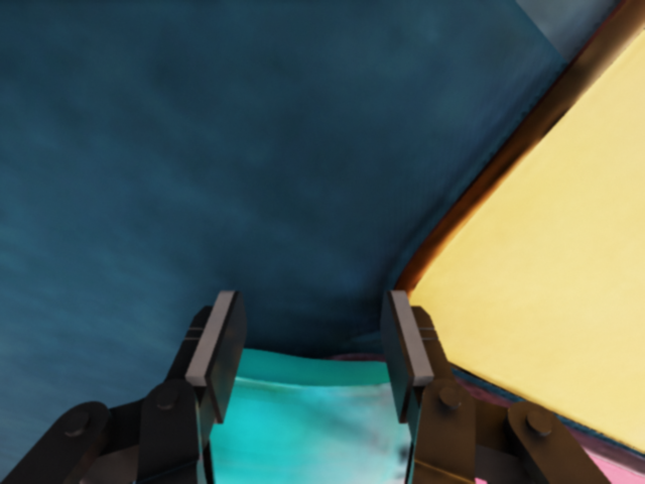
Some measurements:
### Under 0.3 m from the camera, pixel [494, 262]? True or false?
true

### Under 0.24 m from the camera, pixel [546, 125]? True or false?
true

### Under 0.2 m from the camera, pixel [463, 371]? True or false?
true

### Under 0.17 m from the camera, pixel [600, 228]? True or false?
true

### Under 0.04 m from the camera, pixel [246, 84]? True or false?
false

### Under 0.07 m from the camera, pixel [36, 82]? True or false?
false

